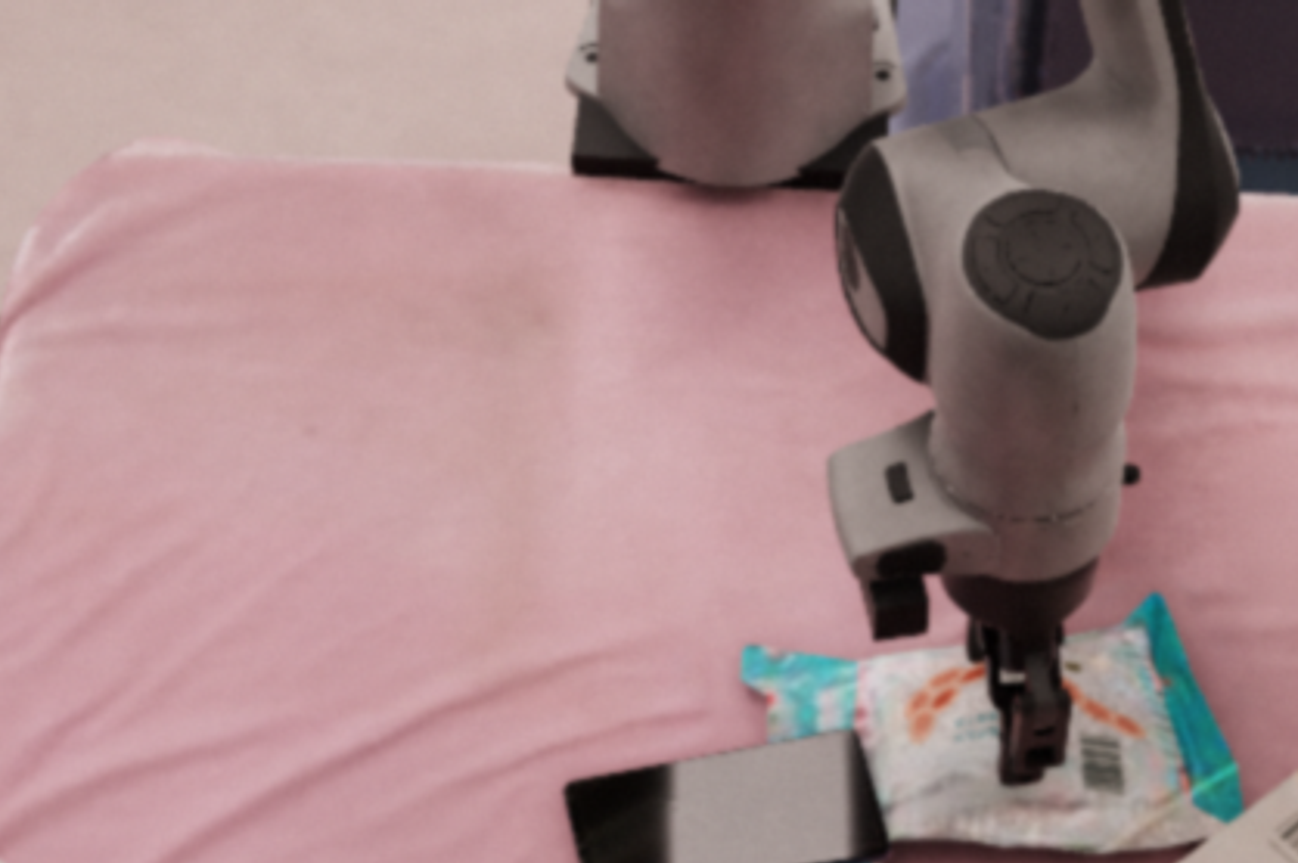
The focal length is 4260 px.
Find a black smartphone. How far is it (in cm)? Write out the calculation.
Location: (768, 790)
Edge pixels: (576, 850), (875, 793)
Size in the image = √((875 - 576)² + (850 - 793)²) = 304 px
True size ≈ 14.7 cm
Depth = focal length · true size / size in the image = 4260 · 14.7 / 304 = 206.0 cm
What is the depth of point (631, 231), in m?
2.296
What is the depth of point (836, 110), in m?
2.299
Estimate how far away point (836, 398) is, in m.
2.233
